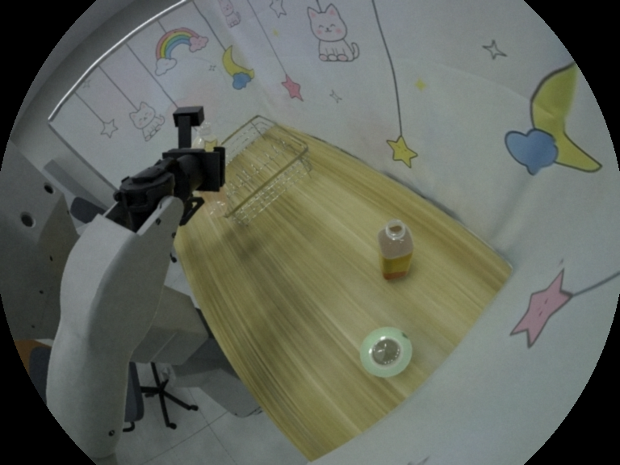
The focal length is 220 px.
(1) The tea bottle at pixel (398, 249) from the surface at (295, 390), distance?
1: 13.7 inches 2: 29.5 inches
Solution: 1
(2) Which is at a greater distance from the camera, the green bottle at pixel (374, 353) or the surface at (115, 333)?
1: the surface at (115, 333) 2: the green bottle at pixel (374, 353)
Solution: 2
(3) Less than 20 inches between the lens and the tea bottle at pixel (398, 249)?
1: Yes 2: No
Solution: 1
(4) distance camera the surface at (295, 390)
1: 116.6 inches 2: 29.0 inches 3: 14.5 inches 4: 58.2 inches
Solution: 3
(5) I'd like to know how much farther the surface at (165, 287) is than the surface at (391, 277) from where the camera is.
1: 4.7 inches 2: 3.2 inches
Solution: 2
